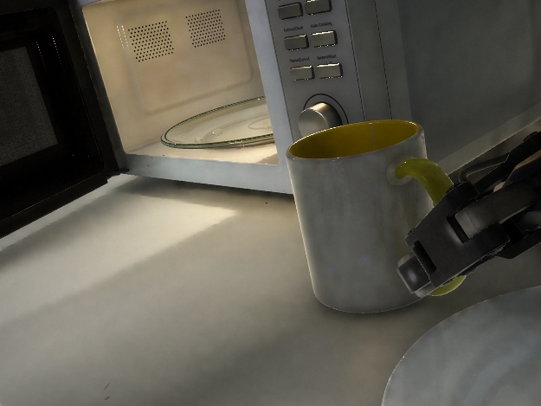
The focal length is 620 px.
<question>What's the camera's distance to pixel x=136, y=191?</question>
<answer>about 745 millimeters</answer>
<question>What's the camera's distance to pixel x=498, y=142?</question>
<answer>about 550 millimeters</answer>
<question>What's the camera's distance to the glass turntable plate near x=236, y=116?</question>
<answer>about 787 millimeters</answer>
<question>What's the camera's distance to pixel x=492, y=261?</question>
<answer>about 387 millimeters</answer>
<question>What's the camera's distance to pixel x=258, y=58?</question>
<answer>about 520 millimeters</answer>
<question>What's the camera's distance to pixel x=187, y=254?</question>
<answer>about 511 millimeters</answer>
